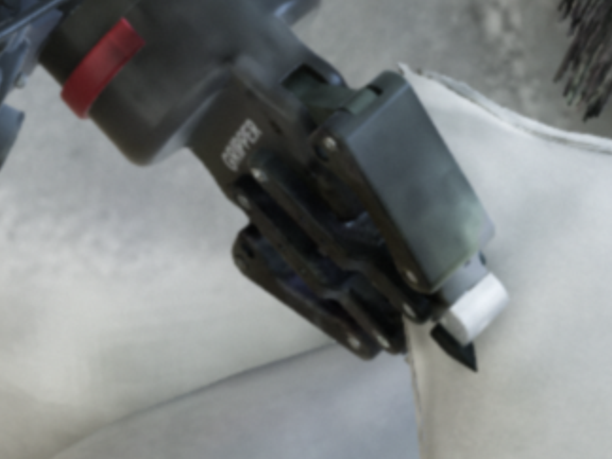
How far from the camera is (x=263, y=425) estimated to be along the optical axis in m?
1.805

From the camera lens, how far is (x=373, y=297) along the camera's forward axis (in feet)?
5.143

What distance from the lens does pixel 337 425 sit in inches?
70.79

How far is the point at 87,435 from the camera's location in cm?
186.5

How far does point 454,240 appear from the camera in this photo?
1.521m

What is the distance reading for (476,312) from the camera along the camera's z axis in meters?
1.535

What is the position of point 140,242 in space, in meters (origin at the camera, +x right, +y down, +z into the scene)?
(-0.056, 0.004, 1.839)

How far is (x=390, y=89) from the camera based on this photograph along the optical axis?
4.942 ft

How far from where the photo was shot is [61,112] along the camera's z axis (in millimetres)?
1838

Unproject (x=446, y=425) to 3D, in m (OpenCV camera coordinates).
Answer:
(0.040, 0.056, 1.545)

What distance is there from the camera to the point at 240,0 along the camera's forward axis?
1.535m
